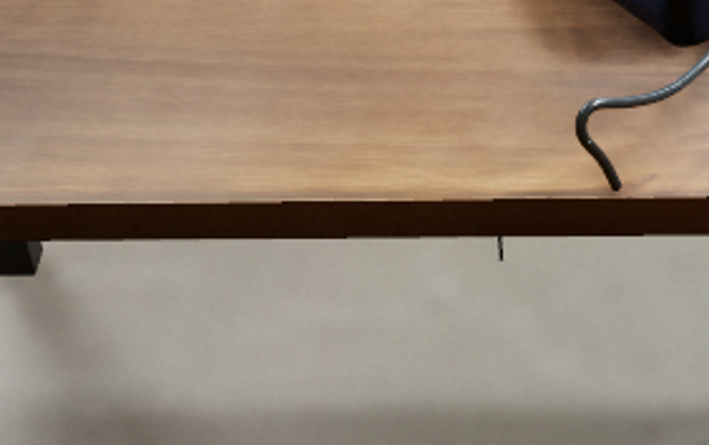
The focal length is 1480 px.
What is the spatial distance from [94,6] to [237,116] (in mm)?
147

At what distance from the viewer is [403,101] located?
30.61 inches

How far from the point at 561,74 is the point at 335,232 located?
15.3 cm

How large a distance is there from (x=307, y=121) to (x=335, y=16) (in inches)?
3.84

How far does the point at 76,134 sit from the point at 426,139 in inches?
7.24

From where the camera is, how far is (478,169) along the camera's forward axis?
0.732 m

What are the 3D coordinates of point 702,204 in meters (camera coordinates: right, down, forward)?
(0.165, -0.008, 0.710)

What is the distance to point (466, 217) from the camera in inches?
28.50

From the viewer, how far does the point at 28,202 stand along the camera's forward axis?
73.6 cm

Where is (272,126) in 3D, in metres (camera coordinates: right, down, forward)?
(-0.042, -0.050, 0.769)

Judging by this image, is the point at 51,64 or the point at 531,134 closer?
the point at 531,134

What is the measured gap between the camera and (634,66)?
2.581ft

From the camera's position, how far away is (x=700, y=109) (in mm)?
756

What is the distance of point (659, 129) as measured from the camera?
746 millimetres

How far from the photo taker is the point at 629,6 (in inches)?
31.81

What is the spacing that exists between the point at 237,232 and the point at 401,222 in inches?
3.24

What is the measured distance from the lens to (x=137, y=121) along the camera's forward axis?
78.0 cm

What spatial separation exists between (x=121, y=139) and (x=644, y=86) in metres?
0.272

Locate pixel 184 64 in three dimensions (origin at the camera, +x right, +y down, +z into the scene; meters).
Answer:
(-0.094, -0.087, 0.817)
